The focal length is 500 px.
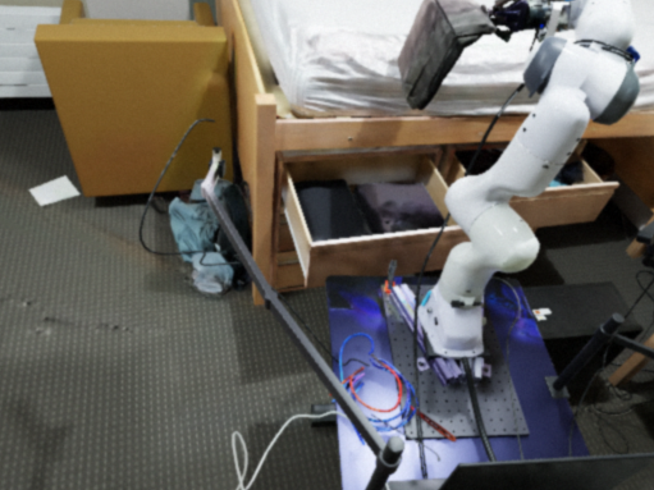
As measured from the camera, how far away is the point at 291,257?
86.31 inches

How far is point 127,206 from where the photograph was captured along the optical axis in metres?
2.623

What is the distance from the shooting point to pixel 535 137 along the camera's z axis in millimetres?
922

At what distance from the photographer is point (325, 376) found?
837 mm

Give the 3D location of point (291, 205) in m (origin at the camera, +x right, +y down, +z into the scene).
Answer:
(-0.127, -0.142, 1.815)

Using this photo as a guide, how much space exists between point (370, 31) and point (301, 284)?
1.148 meters

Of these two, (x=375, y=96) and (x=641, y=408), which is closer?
(x=375, y=96)

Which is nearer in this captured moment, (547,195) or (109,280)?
(547,195)

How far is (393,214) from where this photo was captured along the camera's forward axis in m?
1.844

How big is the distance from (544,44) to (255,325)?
1630 millimetres

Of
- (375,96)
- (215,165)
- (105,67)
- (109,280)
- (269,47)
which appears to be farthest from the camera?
(109,280)

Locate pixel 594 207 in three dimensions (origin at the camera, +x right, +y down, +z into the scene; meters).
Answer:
(1.110, -0.154, 2.038)

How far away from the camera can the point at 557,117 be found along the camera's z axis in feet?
2.928

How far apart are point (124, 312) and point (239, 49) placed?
1.194 metres

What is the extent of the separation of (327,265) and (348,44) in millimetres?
684

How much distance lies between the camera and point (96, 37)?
1.992 metres

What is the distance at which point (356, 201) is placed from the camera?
6.474 feet
